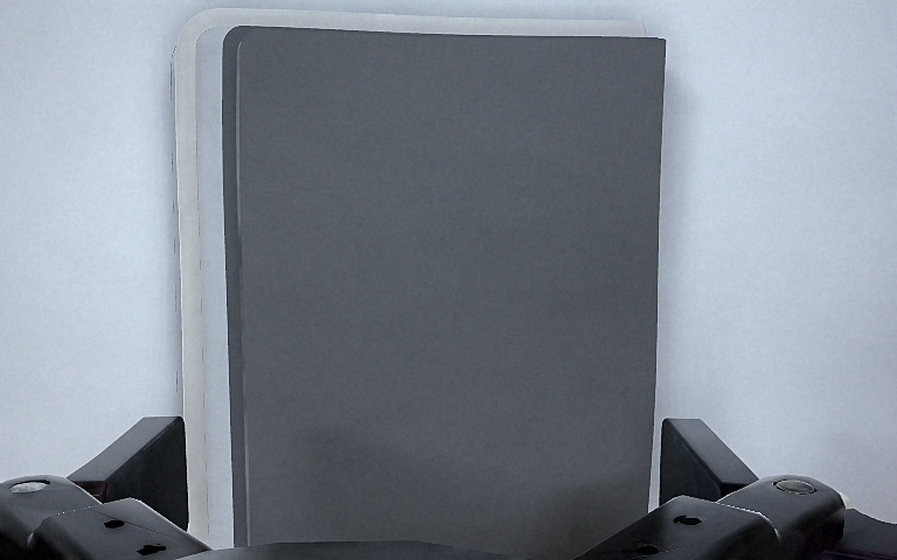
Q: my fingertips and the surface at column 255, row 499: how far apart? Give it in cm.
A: Estimated at 3.9 cm.
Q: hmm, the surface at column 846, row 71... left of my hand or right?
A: Easy: right.
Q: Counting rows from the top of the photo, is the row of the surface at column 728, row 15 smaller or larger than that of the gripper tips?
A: The row number is smaller for the surface at column 728, row 15.
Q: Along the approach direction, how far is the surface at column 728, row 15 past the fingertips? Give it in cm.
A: Around 3.5 cm to go.
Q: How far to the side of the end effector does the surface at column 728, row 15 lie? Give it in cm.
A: From here, 6.5 cm right.
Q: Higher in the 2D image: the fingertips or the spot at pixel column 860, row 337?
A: In the 2D image, the spot at pixel column 860, row 337 appears higher than the fingertips.
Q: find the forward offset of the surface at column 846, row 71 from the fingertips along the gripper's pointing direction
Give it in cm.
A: About 3.5 cm along the axis.
